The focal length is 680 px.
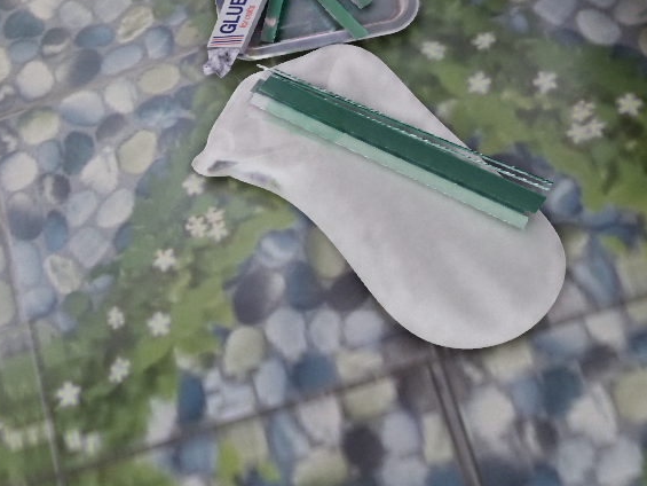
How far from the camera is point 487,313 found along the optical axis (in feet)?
2.039

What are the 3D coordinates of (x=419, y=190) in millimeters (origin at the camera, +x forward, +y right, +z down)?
(636, 91, -49)

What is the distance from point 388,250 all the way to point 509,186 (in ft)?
0.408

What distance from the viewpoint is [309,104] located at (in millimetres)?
658

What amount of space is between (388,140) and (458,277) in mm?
145

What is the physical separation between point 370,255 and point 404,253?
0.107 feet

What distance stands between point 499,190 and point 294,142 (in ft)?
0.660

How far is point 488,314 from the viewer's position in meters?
0.622

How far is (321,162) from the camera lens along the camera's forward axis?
2.150 ft

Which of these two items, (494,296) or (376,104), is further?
(376,104)

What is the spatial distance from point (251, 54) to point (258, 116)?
81 millimetres

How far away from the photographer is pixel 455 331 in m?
0.621

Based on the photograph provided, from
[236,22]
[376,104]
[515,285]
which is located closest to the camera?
[515,285]

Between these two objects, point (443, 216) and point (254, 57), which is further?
point (254, 57)

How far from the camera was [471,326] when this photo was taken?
620 millimetres

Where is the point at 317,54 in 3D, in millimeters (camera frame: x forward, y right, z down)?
(695, -6, -193)

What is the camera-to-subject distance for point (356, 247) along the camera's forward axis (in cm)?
64.3

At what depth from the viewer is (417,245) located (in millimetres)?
627

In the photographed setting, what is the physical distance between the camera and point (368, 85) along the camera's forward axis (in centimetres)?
66.6

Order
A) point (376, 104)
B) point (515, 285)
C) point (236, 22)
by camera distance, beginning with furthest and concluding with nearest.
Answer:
point (236, 22) > point (376, 104) > point (515, 285)

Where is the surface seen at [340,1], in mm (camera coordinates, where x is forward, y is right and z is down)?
(730, 19, -260)

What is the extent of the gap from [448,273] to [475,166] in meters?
0.102
